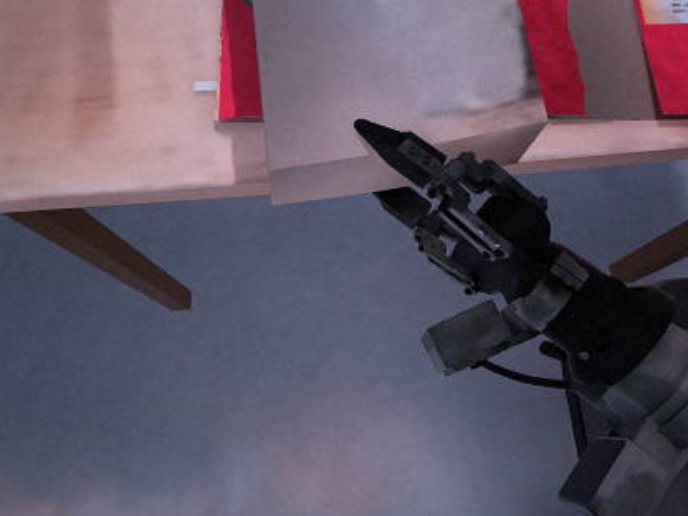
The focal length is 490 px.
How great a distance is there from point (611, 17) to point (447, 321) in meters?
0.34

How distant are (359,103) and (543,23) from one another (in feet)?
0.74

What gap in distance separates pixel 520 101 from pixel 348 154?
11.1 centimetres

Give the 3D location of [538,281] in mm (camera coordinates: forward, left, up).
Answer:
(273, -107, -13)

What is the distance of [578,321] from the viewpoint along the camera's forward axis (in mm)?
266

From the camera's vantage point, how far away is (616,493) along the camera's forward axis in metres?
0.24

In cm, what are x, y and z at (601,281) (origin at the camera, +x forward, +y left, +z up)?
(26.8, -13.8, -1.3)

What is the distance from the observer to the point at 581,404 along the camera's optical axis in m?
0.94

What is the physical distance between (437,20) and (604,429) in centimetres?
79.9

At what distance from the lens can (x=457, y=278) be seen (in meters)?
0.34

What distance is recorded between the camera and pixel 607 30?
0.43 meters

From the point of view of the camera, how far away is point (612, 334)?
257mm

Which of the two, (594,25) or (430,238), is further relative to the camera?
(594,25)

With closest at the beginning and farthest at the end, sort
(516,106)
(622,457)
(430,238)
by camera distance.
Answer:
1. (622,457)
2. (516,106)
3. (430,238)

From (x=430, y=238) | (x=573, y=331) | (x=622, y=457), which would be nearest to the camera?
(x=622, y=457)

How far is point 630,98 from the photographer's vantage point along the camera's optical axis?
40.6 centimetres

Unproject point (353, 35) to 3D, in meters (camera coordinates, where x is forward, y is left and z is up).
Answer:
(0.325, -0.006, 0.145)

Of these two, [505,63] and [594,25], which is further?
[594,25]

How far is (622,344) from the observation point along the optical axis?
252 mm

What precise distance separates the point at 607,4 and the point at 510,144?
222 mm

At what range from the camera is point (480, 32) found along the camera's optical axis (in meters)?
0.32

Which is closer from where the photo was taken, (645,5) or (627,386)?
(627,386)
